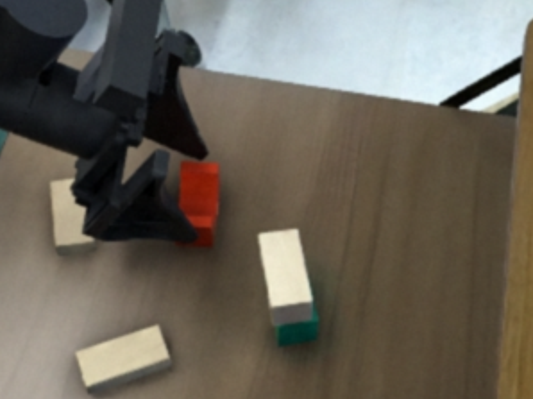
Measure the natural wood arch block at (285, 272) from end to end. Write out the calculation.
Actual span ≈ 6.7 cm
Opposite edges: (278, 231), (294, 323)
Span in the image = √((294 − 278)² + (323 − 231)²) = 93 px
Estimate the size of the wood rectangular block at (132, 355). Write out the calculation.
Actual span ≈ 6.0 cm
Opposite edges: (82, 373), (165, 345)
Span in the image = √((165 − 82)² + (373 − 345)²) = 88 px
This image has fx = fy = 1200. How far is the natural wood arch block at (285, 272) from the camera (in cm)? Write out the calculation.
Distance from the camera = focal length × actual span ÷ span in the image = 1200 × 6.7 ÷ 93 = 86.5 cm
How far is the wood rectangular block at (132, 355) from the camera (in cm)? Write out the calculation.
Distance from the camera = focal length × actual span ÷ span in the image = 1200 × 6.0 ÷ 88 = 81.8 cm
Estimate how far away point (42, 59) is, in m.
0.76
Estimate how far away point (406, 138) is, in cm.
100.8
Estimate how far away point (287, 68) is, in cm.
193.8
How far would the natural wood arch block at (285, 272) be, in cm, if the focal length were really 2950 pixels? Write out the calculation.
Distance from the camera = focal length × actual span ÷ span in the image = 2950 × 6.7 ÷ 93 = 212.5 cm
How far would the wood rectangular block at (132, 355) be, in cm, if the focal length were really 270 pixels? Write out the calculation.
Distance from the camera = focal length × actual span ÷ span in the image = 270 × 6.0 ÷ 88 = 18.4 cm
